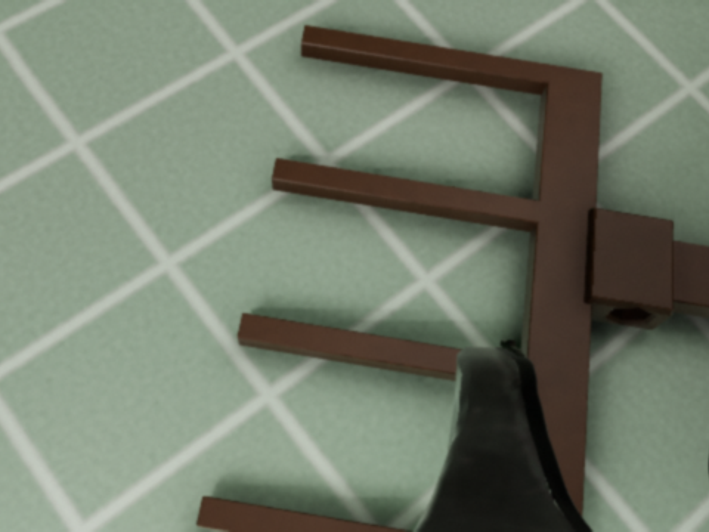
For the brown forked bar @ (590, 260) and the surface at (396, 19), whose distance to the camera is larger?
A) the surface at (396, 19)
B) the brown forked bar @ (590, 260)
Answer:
A) the surface at (396, 19)
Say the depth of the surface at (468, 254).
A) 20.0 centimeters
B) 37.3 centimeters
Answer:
A) 20.0 centimeters
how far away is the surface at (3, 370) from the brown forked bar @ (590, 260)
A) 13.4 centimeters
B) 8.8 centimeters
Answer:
A) 13.4 centimeters
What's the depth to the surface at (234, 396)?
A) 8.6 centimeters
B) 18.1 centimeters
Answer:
B) 18.1 centimeters
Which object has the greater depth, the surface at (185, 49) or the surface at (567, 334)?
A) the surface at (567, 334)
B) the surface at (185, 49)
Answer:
B) the surface at (185, 49)
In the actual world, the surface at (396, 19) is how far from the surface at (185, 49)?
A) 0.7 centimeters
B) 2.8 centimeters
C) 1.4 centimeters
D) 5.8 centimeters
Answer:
D) 5.8 centimeters
